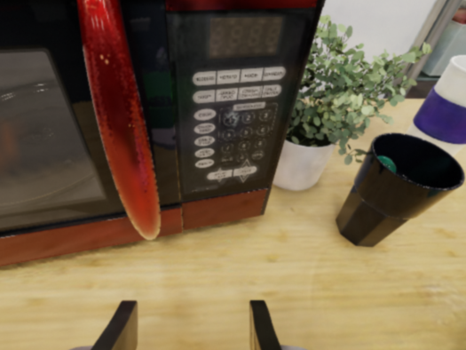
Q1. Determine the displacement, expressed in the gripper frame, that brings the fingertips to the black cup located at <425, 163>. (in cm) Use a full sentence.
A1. To touch the black cup located at <425, 163>, the robot must shift its gripper 23.6 centimetres right, 7.2 centimetres up and 14.2 centimetres forward.

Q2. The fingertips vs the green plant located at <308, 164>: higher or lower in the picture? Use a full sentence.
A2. In the picture, the fingertips appear lower than the green plant located at <308, 164>.

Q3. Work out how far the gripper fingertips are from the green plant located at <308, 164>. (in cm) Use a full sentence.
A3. The separation between the fingertips and the green plant measures 25.8 centimetres.

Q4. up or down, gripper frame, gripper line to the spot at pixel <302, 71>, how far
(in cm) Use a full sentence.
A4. In the eye-in-hand camera, the up/down gap between the gripper's aim and the spot at pixel <302, 71> is 14.2 centimetres up.

